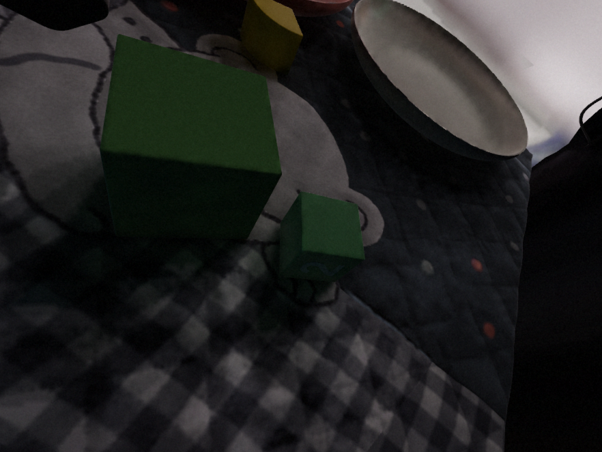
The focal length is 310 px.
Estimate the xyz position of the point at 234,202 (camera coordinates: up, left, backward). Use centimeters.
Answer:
(0.9, 2.3, -11.6)

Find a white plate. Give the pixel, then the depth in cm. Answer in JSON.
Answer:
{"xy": [381, 31], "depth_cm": 29.9}

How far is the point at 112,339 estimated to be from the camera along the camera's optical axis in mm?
111

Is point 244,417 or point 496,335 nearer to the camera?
point 244,417

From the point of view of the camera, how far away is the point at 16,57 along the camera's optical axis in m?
0.15

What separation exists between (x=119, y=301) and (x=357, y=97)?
0.697 feet

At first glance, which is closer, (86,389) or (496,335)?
(86,389)

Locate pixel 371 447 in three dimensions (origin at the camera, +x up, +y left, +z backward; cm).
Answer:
(-8.8, -2.9, -11.8)

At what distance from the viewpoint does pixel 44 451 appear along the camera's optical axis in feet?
0.30

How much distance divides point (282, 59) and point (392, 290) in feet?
0.54

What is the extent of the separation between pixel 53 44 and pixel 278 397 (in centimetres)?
18.7

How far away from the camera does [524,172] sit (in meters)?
0.30

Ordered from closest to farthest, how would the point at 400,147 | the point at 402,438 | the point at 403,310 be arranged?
the point at 402,438, the point at 403,310, the point at 400,147

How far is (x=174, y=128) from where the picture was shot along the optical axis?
0.322 feet

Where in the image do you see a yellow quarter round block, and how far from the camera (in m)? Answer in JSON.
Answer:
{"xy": [276, 32], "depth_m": 0.195}

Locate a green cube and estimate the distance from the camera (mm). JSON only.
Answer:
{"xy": [204, 148], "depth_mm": 98}

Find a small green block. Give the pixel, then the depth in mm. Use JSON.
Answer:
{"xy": [304, 244], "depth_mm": 120}

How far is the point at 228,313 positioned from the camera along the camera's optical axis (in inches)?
5.02

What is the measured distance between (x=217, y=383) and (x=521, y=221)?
0.889 feet

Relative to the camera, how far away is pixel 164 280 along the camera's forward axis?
12.5cm

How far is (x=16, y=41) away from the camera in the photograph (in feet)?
0.50
